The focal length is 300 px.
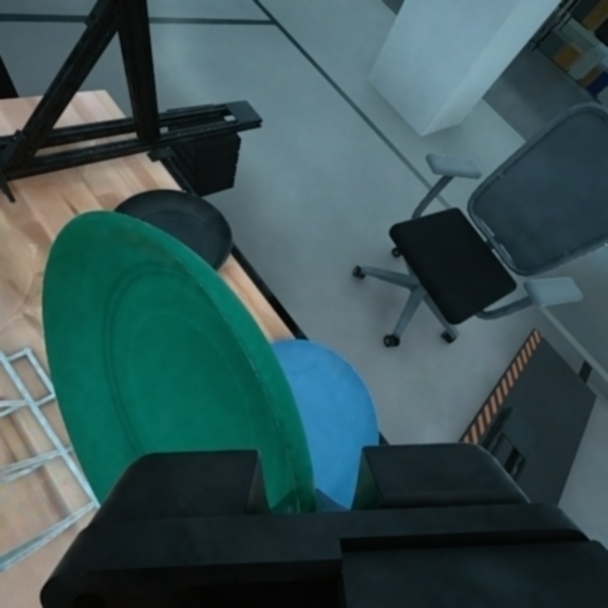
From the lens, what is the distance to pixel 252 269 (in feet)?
1.821

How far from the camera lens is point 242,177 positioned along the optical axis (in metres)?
1.726

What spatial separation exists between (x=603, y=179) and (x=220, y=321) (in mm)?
1517

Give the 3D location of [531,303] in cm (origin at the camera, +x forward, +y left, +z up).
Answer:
(111.5, -85.9, 0.2)

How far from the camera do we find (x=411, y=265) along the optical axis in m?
1.244

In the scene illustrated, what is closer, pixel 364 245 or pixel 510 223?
pixel 510 223

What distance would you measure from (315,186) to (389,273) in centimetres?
76.5

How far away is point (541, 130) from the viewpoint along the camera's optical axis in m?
1.134

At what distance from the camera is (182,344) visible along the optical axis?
187 millimetres

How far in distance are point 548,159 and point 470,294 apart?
0.598 meters

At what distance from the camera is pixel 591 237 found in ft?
3.642

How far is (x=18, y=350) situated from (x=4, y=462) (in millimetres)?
133

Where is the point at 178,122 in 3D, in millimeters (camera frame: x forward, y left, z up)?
(642, 274, 396)

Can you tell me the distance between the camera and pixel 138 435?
25.0 centimetres

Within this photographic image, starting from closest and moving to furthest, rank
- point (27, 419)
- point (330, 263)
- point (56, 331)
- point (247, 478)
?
point (247, 478), point (56, 331), point (27, 419), point (330, 263)

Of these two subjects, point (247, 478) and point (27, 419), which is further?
point (27, 419)

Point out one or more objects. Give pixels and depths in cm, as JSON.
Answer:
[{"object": "white wire dish rack", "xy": [57, 528], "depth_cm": 25.3}, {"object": "chair", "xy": [570, 158], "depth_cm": 111.4}]

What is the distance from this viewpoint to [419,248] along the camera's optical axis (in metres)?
1.231
